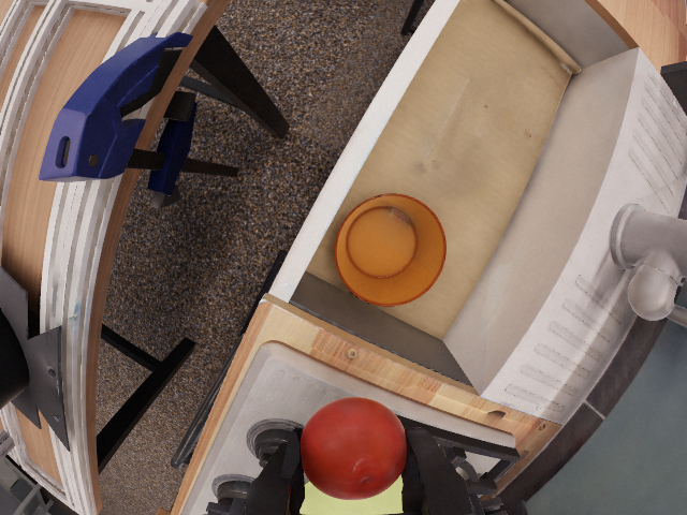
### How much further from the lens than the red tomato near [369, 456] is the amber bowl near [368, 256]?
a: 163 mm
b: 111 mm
a

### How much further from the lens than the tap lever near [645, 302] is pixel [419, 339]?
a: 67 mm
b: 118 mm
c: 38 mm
b

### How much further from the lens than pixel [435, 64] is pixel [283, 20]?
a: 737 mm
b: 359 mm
b

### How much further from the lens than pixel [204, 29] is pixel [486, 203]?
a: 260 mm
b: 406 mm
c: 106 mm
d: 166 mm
c

